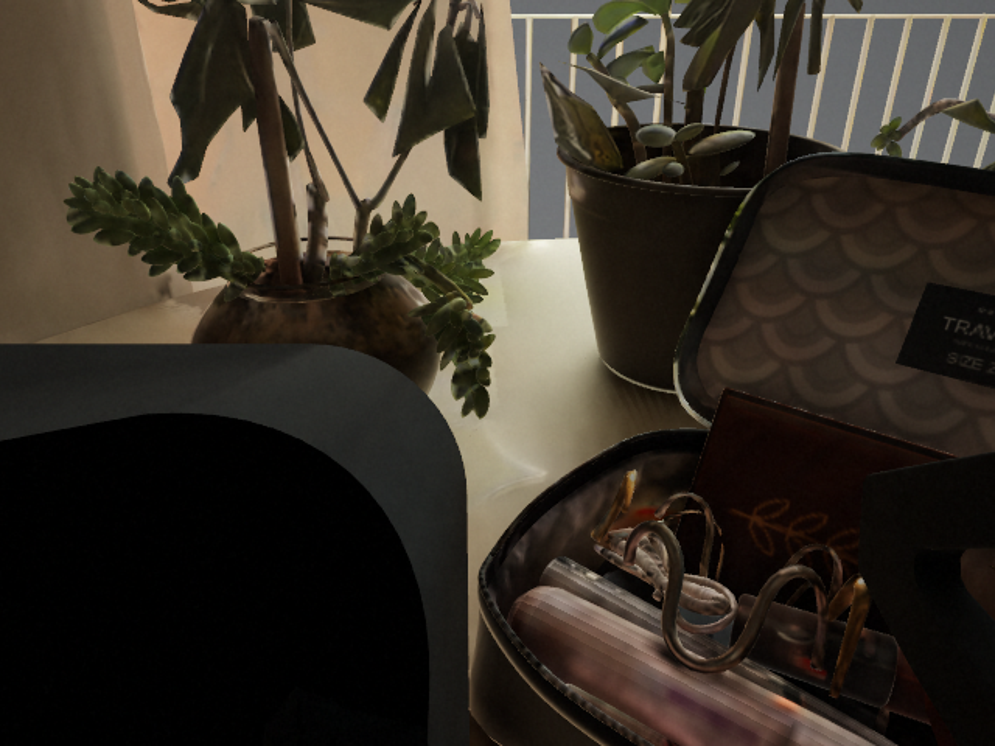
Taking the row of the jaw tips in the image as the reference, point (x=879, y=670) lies below it.
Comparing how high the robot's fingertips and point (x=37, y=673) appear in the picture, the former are higher.
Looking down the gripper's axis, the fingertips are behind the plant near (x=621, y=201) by 24.0 centimeters.
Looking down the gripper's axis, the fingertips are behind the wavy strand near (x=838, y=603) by 8.6 centimeters.
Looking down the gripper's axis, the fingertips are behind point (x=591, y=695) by 8.1 centimeters.
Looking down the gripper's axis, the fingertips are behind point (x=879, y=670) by 8.3 centimeters.
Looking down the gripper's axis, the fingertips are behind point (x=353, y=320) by 20.2 centimeters.
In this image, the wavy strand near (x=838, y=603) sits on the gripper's right.
